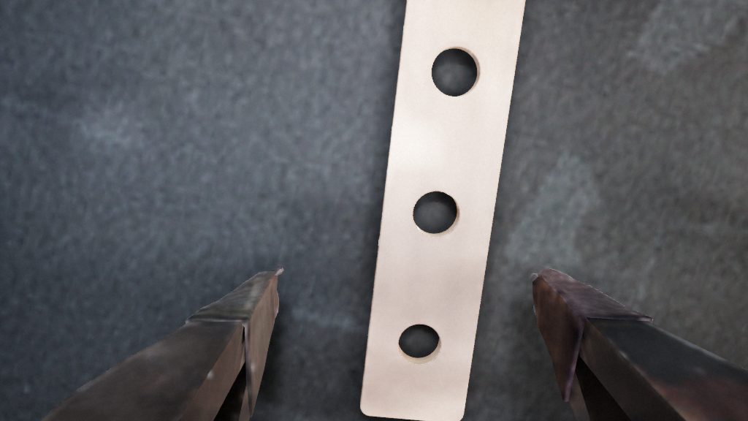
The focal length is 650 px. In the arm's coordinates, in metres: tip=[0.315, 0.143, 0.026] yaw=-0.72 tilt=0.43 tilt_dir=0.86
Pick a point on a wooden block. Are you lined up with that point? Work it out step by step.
Wooden block: at (455, 135)
Where the gripper would land: (403, 266)
Gap right in the picture ≈ 0.012 m
Gap up in the picture ≈ 0.033 m
Picture right, in the arm's axes = (cos(yaw), sin(yaw)) = (cos(-0.72), sin(-0.72)) = (0.752, -0.659)
Picture up, in the arm's axes = (-sin(yaw), cos(yaw)) = (0.659, 0.752)
Move = gap right × picture right + gap up × picture up = 0.012 × (0.752, -0.659) + 0.033 × (0.659, 0.752) = (0.031, 0.017) m
New position = tip + move = (0.315, 0.143) + (0.031, 0.017) = (0.346, 0.160) m
Length of the move = √(0.031² + 0.017²) = 0.035 m
Lined up (within 0.02 m)? 0.035 ≥ 0.02, so no
